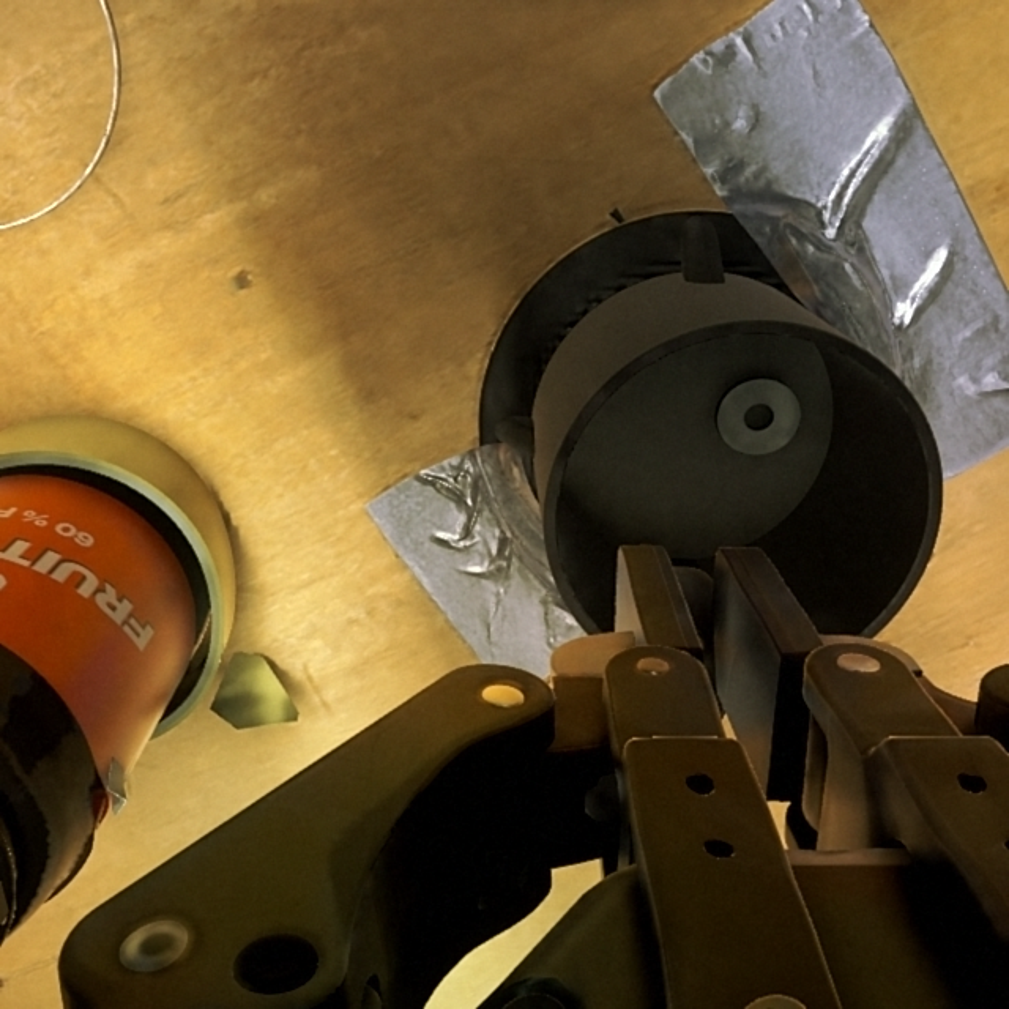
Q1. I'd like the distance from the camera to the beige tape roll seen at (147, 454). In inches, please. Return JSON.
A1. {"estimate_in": 10.4}

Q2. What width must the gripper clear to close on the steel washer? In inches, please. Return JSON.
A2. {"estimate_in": 0.8}

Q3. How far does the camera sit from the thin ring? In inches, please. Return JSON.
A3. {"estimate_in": 9.5}

